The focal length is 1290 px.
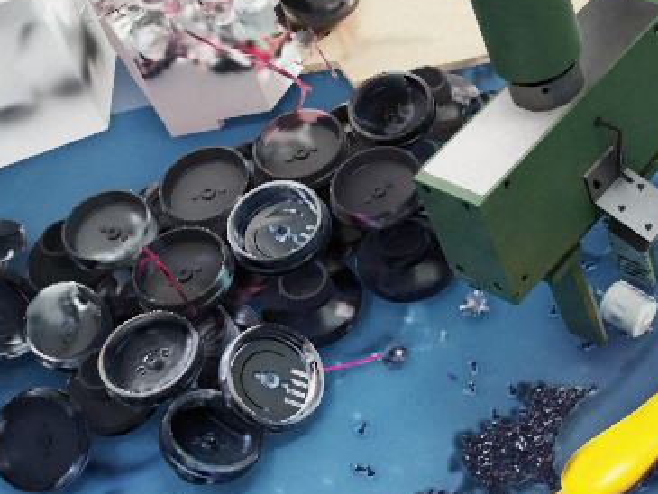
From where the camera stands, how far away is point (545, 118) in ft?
1.95

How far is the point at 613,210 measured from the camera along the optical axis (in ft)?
2.05

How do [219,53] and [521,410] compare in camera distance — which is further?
[219,53]

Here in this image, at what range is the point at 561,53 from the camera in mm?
574

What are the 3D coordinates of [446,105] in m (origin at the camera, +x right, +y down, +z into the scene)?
(0.075, -0.091, 0.829)

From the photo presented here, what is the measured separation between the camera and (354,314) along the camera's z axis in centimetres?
75.2

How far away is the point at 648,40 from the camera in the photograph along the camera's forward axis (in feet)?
2.02

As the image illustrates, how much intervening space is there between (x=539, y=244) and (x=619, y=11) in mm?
124

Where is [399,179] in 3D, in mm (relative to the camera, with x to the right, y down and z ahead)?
(42, -41, 779)

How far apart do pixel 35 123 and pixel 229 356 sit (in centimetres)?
27.4

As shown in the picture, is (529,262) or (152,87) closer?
(529,262)

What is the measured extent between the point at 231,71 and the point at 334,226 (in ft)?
0.45

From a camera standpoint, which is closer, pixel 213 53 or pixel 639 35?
pixel 639 35

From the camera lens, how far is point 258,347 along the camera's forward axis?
72.9 cm

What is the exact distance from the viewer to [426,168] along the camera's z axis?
0.60 meters

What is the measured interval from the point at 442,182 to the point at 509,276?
0.06m

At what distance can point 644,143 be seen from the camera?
643 mm
